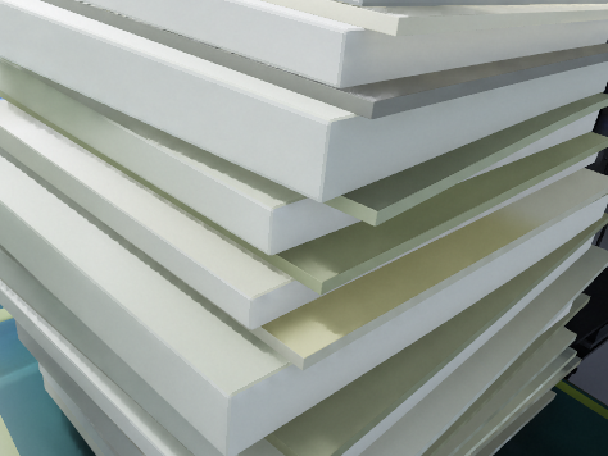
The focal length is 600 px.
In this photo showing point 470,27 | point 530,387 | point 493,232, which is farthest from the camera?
point 530,387

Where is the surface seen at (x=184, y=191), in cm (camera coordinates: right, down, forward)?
(-4.7, -1.4, 24.0)

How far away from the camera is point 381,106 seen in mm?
191

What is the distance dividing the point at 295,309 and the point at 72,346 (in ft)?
0.425

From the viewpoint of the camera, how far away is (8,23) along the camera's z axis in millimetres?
294

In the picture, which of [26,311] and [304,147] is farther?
[26,311]

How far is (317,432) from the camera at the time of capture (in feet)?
0.691

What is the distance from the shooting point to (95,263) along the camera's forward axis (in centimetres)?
24.4

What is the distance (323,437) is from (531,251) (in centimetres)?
17.2

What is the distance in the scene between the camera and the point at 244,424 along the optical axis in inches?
7.62

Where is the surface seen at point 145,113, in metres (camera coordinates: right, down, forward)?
(-0.062, -0.045, 0.245)

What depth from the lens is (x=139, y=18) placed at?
0.253 metres

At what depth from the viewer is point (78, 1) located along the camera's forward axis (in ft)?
0.914

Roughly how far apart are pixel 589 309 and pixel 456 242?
4.214 feet

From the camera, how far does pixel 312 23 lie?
7.66 inches

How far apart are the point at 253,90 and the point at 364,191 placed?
51 mm

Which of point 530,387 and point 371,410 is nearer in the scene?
point 371,410

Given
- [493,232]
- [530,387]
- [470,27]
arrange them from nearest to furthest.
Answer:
[470,27]
[493,232]
[530,387]

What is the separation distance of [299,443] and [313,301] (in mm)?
52

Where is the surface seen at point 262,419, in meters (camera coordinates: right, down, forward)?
(-0.014, 0.065, 0.200)

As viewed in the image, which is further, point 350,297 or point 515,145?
point 515,145

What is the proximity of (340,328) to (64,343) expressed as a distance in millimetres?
150

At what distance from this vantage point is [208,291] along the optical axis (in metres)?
0.216
